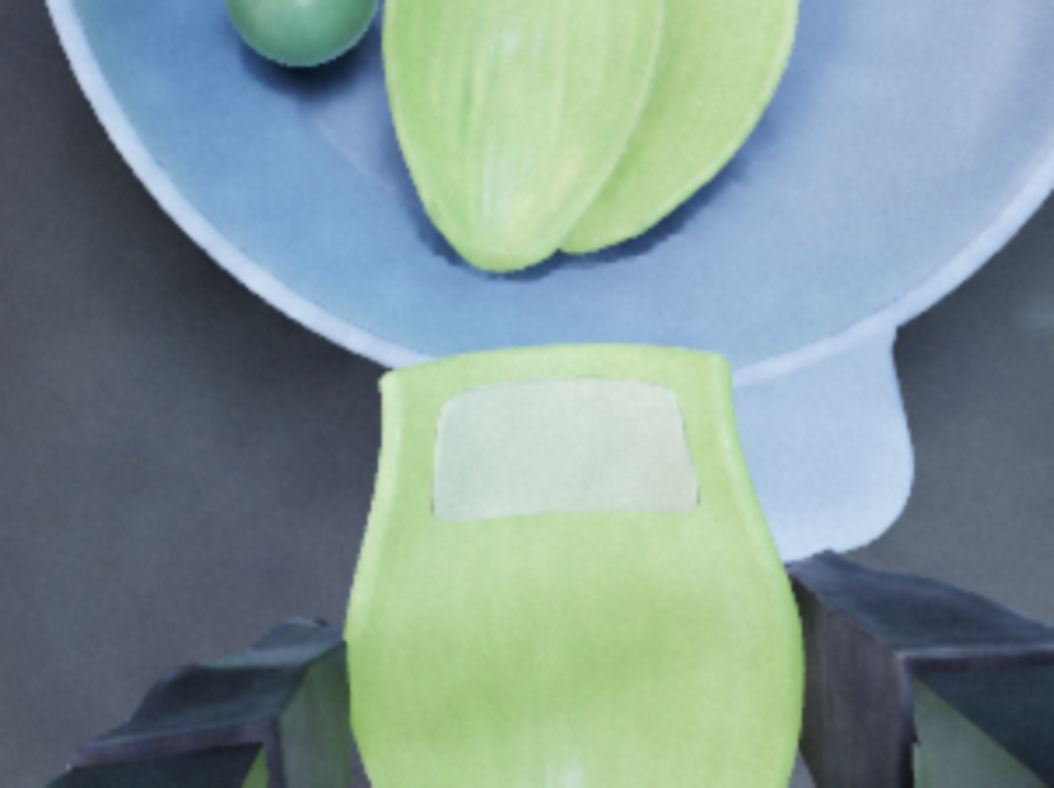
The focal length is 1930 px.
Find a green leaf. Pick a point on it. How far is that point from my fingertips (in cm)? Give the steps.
Where the fingertips would meet: at (562, 614), depth ≈ 14.7 cm
Green leaf: at (541, 120), depth ≈ 24.0 cm
Forward = object depth - fingertip depth = 24.0 - 14.7 = 9.3 cm
Right of the fingertips ≈ 0.3 cm
Down from the fingertips ≈ -4.5 cm
Total distance = √(forward² + right² + down²) = √(9.3² + 0.3² + (-4.5)²) = 10.3 cm
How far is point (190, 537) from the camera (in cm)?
24.7
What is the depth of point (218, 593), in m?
0.247
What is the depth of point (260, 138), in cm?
24.0
